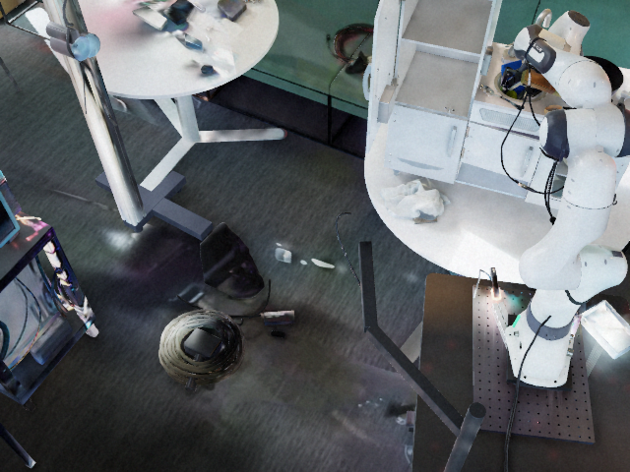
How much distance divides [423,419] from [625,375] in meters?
0.584

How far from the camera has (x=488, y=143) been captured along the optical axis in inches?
87.92

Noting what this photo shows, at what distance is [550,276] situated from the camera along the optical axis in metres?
1.654

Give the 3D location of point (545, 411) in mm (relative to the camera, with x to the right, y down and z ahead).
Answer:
(613, 467, 1860)

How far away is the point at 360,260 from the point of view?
163.2cm

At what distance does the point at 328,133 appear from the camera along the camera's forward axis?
3.600 m

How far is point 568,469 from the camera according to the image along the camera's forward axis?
1.778 meters

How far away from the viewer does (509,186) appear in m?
2.411

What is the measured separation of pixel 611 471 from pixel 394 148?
1195 mm

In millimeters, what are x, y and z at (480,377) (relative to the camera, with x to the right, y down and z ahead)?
(455, 388, 1923)

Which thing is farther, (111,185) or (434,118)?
(111,185)

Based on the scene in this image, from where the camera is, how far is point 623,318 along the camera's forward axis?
2051 mm

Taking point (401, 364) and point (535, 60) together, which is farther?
point (535, 60)

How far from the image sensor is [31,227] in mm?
2422

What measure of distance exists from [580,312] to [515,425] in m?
0.437

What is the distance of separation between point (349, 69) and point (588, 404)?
2.048m
